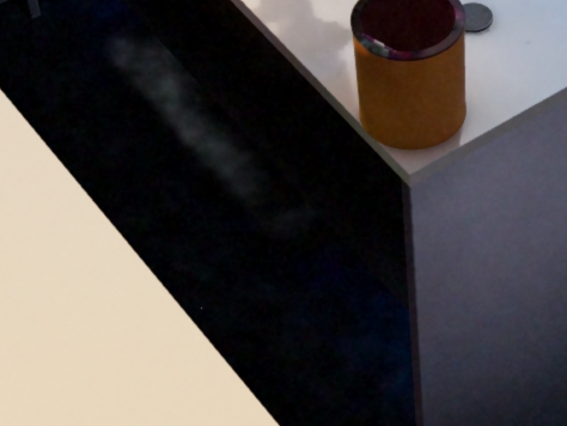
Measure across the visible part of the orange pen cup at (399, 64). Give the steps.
Actual size ≈ 10.4 cm
Endpoints: (355, 65), (465, 63)
Size in pixels = √((465 - 355)² + (65 - 63)²) = 110 px
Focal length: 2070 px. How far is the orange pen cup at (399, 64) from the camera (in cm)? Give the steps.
Distance = focal length · actual size / size in pixels = 2070 · 10.4 / 110 = 195.7 cm
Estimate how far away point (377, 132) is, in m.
2.002
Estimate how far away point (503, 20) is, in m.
2.130
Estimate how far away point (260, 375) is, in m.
2.734
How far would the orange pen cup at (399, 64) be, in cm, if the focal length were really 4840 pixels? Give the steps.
Distance = focal length · actual size / size in pixels = 4840 · 10.4 / 110 = 457.6 cm
